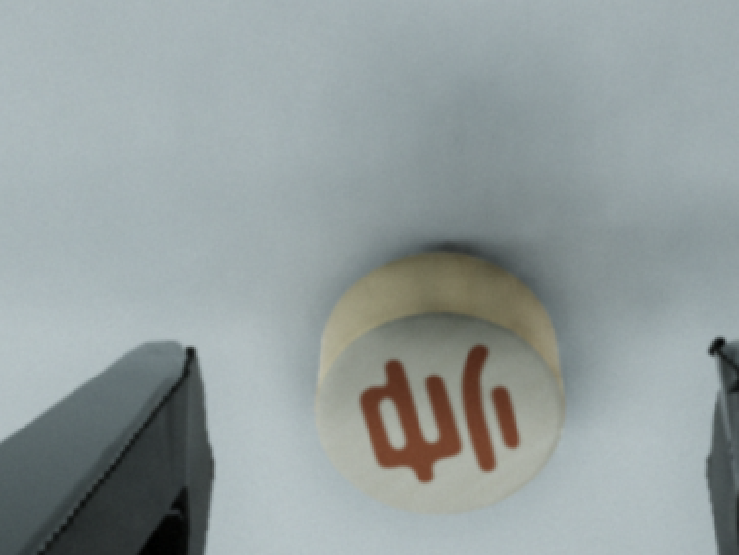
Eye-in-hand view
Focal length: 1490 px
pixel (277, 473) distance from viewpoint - 16.7 centimetres
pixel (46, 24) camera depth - 14.1 centimetres
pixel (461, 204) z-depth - 15.0 centimetres
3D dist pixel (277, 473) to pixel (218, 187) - 3.6 centimetres
